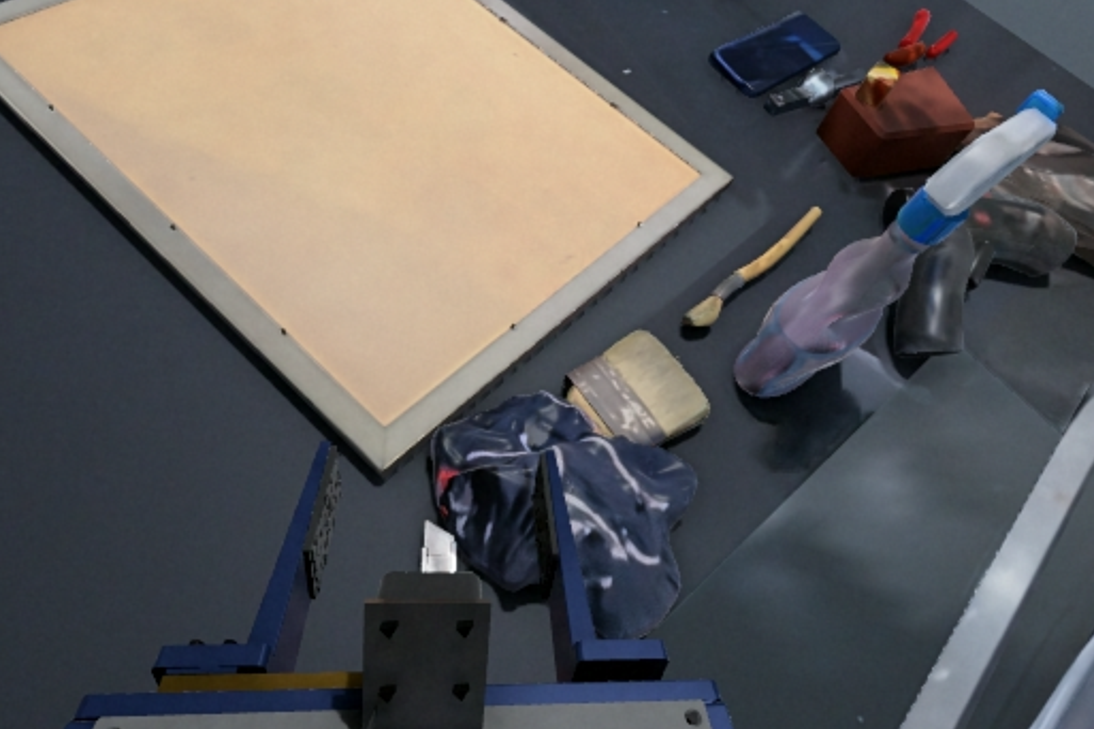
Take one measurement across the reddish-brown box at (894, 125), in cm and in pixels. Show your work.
Actual size ≈ 12.5 cm
Opposite edges: (825, 143), (964, 108)
Apparent size = √((964 − 825)² + (143 − 108)²) = 143 px
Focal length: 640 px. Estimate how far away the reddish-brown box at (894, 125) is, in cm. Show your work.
Depth = focal length × actual size ÷ apparent size = 640 × 12.5 ÷ 143 = 55.9 cm
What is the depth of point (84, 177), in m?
0.432
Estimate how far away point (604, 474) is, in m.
0.383
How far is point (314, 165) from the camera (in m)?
0.472
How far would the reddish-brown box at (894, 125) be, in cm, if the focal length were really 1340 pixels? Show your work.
Depth = focal length × actual size ÷ apparent size = 1340 × 12.5 ÷ 143 = 117.1 cm
